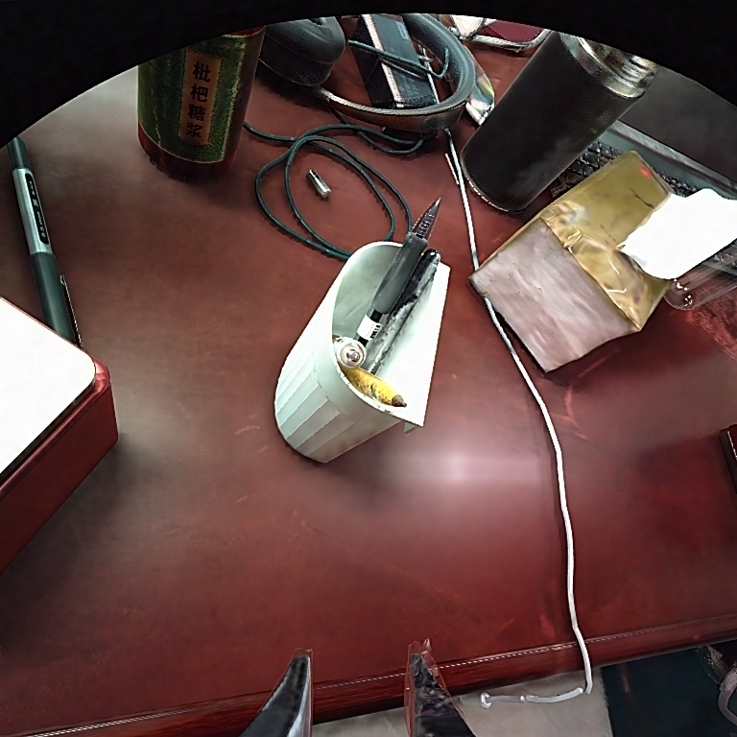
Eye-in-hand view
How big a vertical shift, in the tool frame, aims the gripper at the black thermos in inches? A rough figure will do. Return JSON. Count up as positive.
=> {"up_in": 8}
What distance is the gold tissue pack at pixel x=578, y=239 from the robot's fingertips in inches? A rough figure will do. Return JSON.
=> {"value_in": 12}
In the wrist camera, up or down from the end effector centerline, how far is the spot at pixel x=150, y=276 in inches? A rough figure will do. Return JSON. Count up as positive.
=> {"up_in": 3}
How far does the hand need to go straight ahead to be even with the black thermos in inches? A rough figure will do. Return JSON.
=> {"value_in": 12}
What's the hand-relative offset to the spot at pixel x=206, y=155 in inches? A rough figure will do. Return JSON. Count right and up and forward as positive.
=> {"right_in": -4, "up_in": 6, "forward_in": 9}
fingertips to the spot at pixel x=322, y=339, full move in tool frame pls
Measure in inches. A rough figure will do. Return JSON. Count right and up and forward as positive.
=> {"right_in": -1, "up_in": 2, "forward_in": 4}
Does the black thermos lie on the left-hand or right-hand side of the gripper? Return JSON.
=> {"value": "right"}
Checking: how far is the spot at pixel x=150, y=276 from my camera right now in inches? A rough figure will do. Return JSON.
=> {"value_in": 11}
